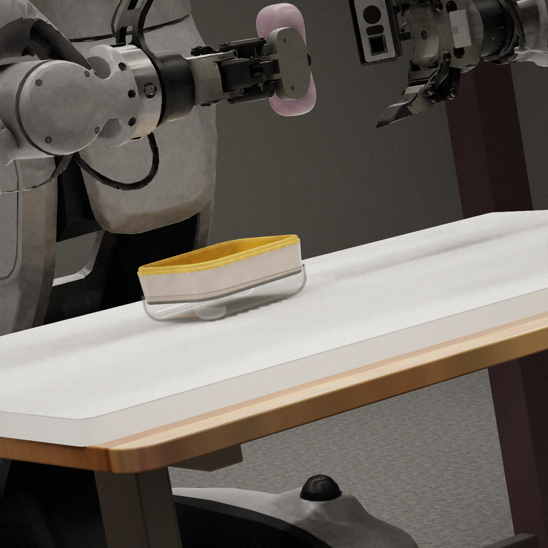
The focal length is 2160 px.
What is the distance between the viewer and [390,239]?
218.7 centimetres

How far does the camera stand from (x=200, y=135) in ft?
7.137

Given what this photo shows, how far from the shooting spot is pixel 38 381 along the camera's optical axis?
5.329 feet

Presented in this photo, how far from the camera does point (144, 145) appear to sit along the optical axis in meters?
2.129

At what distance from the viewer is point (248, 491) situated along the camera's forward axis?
2585 millimetres

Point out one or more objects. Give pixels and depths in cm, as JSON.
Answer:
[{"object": "clear plastic container", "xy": [261, 290], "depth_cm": 181.6}, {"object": "soap dish", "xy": [208, 271], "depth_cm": 177.9}]

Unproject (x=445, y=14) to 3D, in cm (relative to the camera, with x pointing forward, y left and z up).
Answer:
(192.1, -15.3, 23.1)

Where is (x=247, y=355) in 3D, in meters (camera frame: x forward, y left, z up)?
(1.576, 0.019, -0.059)

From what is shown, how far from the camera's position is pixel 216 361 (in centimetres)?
156.9

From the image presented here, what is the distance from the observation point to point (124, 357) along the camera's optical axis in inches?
65.93

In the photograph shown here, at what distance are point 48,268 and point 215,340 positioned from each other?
531mm

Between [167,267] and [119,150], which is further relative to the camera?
[119,150]

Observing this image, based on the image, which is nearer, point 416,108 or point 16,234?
point 416,108

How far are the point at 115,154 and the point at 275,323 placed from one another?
1.482 ft

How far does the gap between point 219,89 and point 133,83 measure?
83mm

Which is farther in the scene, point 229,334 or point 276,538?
point 276,538

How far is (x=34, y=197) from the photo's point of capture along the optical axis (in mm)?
2141

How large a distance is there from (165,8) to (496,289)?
59.3cm
